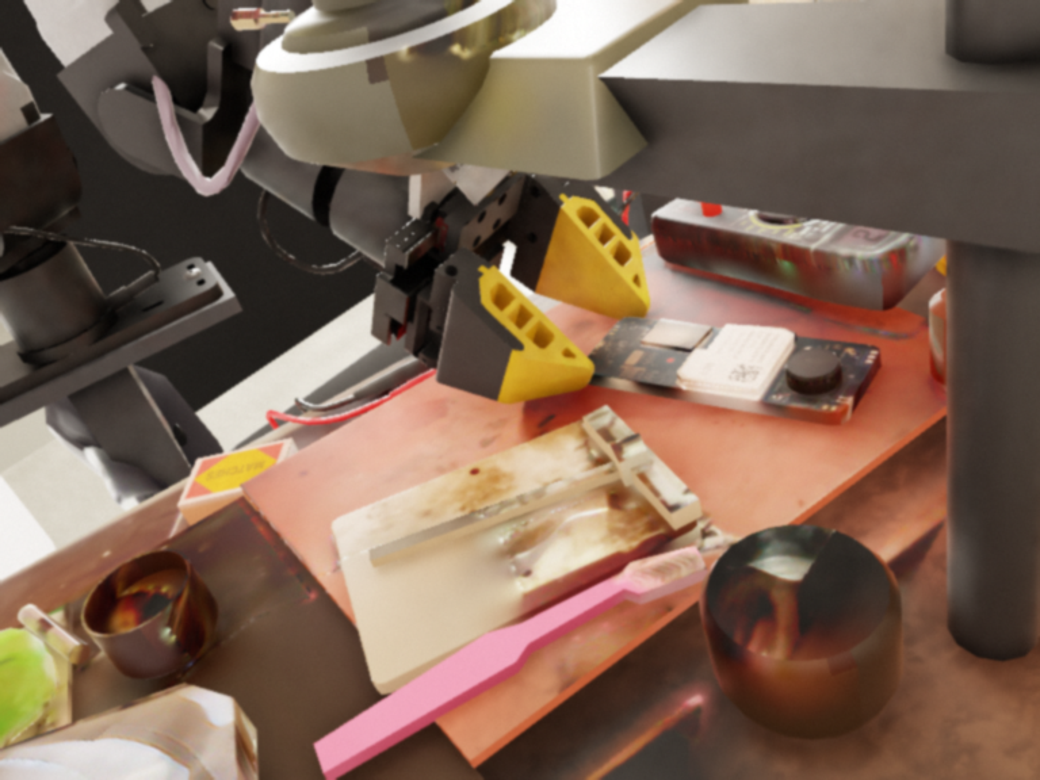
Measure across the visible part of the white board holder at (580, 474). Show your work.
Physical size ≈ 12.2 cm
Edge pixels: (353, 610), (659, 458)
Apparent size = √((659 − 353)² + (610 − 458)²) = 342 px
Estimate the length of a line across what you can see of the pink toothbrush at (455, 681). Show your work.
Physical size ≈ 13.6 cm
Edge pixels: (318, 756), (697, 551)
Apparent size = √((697 − 318)² + (756 − 551)²) = 431 px
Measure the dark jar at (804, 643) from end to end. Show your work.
Physical size ≈ 6.3 cm
Edge pixels: (791, 524), (815, 739)
Apparent size = √((815 − 791)² + (739 − 524)²) = 216 px
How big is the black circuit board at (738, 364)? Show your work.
Physical size ≈ 12.0 cm
Edge pixels: (599, 341), (867, 387)
Apparent size = √((867 − 599)² + (387 − 341)²) = 272 px
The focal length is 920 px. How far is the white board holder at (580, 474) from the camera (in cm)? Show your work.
Distance from the camera = focal length × physical size ÷ apparent size = 920 × 12.2 ÷ 342 = 32.8 cm
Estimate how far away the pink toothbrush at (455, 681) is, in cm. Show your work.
Distance from the camera = focal length × physical size ÷ apparent size = 920 × 13.6 ÷ 431 = 29.0 cm
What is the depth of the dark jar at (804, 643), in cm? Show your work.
Distance from the camera = focal length × physical size ÷ apparent size = 920 × 6.3 ÷ 216 = 26.8 cm
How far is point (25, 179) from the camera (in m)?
0.529
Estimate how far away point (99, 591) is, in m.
0.350
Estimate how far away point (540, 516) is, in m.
0.340
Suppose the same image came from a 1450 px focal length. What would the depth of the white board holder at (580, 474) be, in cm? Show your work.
Distance from the camera = focal length × physical size ÷ apparent size = 1450 × 12.2 ÷ 342 = 51.7 cm
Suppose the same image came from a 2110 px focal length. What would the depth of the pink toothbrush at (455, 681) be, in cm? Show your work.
Distance from the camera = focal length × physical size ÷ apparent size = 2110 × 13.6 ÷ 431 = 66.6 cm
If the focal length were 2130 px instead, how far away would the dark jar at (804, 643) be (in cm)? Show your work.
Distance from the camera = focal length × physical size ÷ apparent size = 2130 × 6.3 ÷ 216 = 62.1 cm
